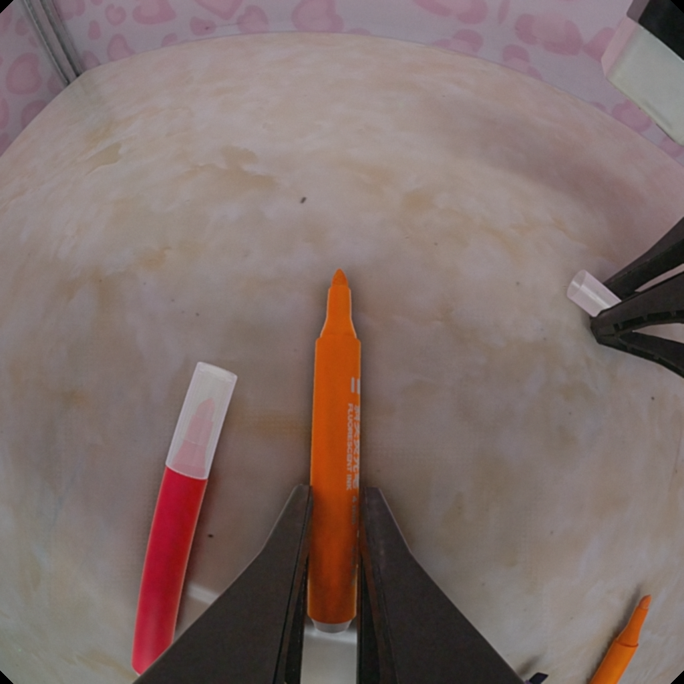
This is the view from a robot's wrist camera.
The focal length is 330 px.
For this image, is the pen cap @ <200, 399> less than 5cm away from the camera?
Answer: Nope
From the camera, how far is point <224, 133> (cm)?
Answer: 16.0cm
From this vantage point, how far off is point <69, 164> (cm)?
Answer: 16.2cm
